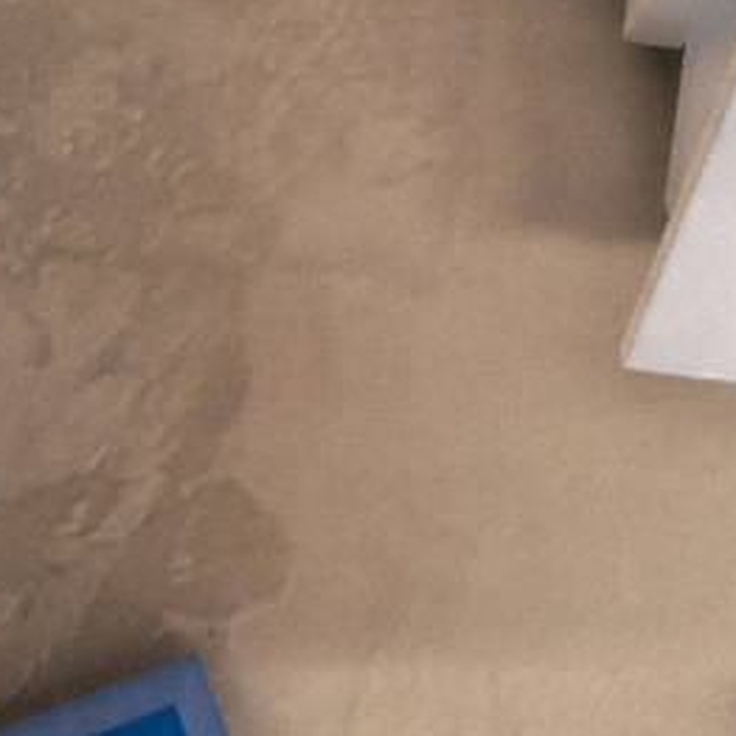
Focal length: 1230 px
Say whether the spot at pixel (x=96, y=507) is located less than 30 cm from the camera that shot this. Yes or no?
yes

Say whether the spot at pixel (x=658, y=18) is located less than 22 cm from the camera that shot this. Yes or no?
yes

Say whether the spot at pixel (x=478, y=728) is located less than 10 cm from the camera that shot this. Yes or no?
no

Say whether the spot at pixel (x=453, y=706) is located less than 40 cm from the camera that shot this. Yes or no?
yes

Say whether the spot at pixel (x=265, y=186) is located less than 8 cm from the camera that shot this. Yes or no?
no

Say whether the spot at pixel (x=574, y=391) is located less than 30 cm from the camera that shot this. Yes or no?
yes

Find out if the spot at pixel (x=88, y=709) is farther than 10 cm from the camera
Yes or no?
yes

